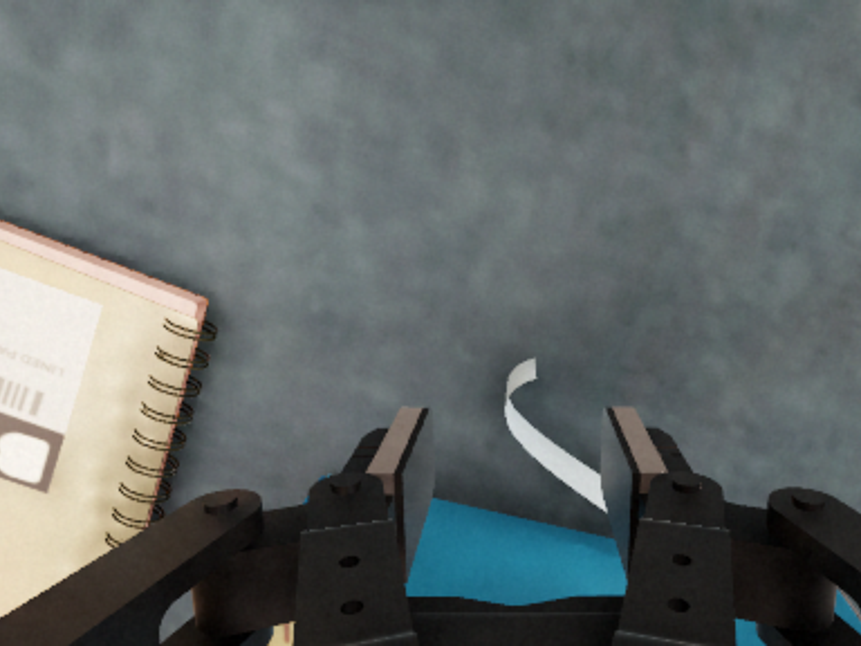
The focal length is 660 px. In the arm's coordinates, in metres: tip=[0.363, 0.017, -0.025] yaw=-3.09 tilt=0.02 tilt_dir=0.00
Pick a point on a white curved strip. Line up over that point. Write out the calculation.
White curved strip: pixel (539, 445)
Going straight down, the gripper lands at: (519, 395)
Gap right in the image: about 0.006 m
Gap up in the image: about -0.011 m
Image right, in the arm's axes = (cos(yaw), sin(yaw)) = (cos(-3.09), sin(-3.09)) = (-0.999, -0.052)
Image up, in the arm's axes = (-sin(yaw), cos(yaw)) = (0.052, -0.999)
Move = gap right * image right + gap up * image up = 0.006 * (-0.999, -0.052) + (-0.011) * (0.052, -0.999) = (-0.007, 0.011) m
Goal = tip + move = (0.363, 0.017) + (-0.007, 0.011) = (0.356, 0.028) m
Distance to move = sqrt((-0.007)^2 + 0.011^2) = 0.013 m
Lined up before the move (within 0.02 m)? 0.013 < 0.02, so yes
